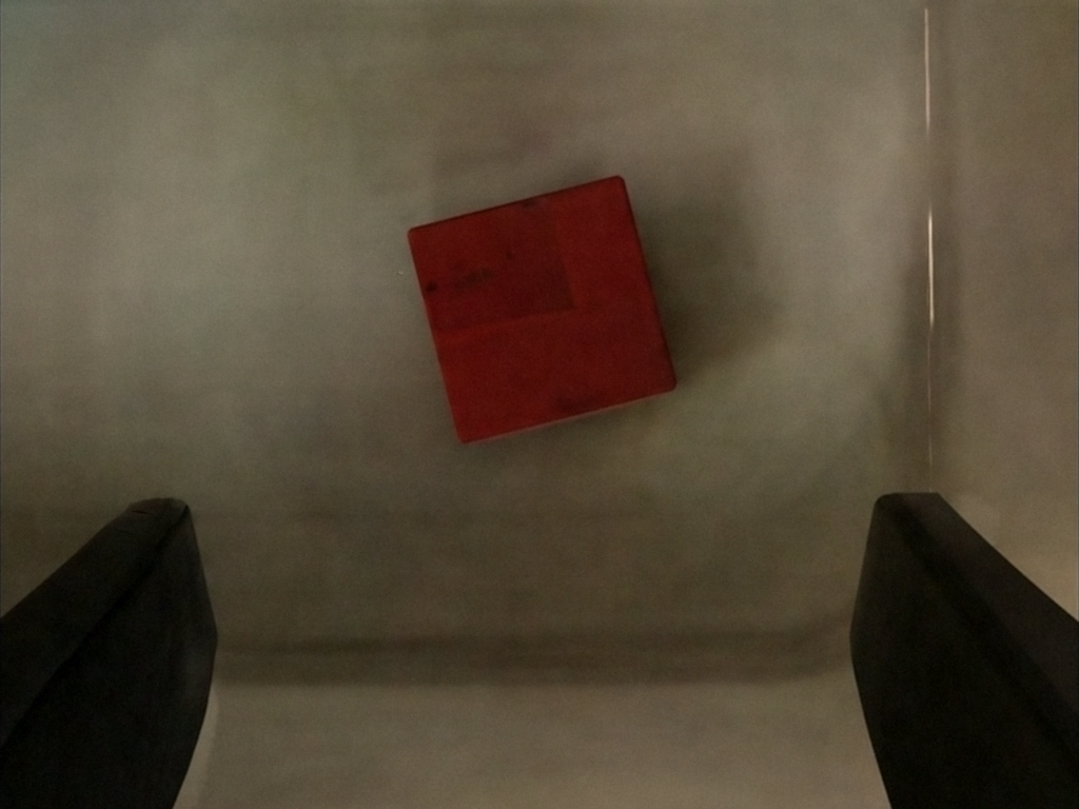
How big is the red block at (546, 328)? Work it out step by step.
True span ≈ 5.0 cm
Endpoints: (514, 201), (570, 421)
Apparent span = √((570 − 514)² + (421 − 201)²) = 227 px
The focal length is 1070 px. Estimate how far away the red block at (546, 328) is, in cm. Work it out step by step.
Depth = focal length × true span ÷ apparent span = 1070 × 5.0 ÷ 227 = 23.6 cm
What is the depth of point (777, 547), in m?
0.283
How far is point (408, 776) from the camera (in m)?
0.206
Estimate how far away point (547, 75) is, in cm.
28.8
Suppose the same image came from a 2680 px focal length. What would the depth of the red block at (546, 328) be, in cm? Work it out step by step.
Depth = focal length × true span ÷ apparent span = 2680 × 5.0 ÷ 227 = 59.0 cm
